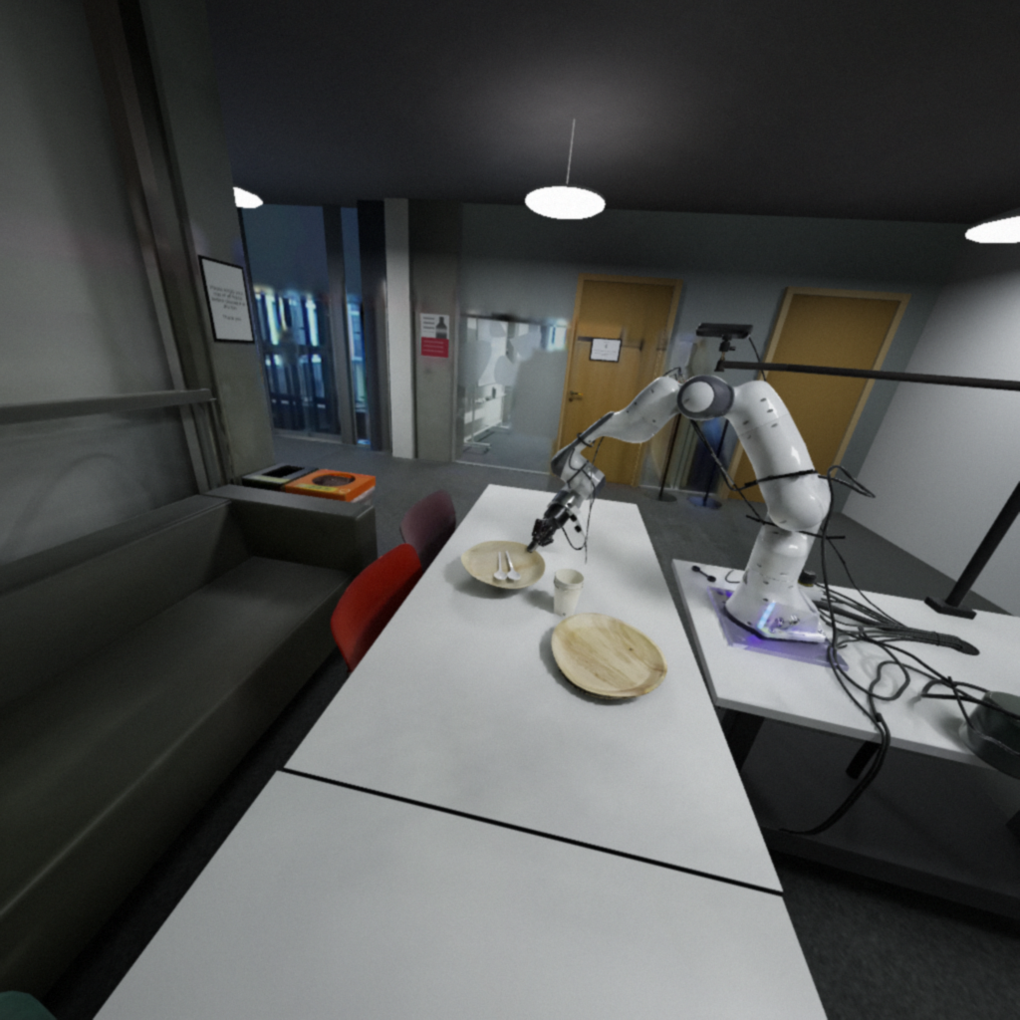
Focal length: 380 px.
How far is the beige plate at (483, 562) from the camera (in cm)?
114.0
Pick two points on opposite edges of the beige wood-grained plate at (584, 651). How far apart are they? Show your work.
True span ≈ 25.1 cm
Edge pixels: (551, 638), (665, 675)
Span in the image = sqrt((665 - 551)^2 + (675 - 638)^2) = 120 px
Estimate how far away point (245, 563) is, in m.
1.746
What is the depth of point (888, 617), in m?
1.102
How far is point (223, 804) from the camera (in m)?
1.197
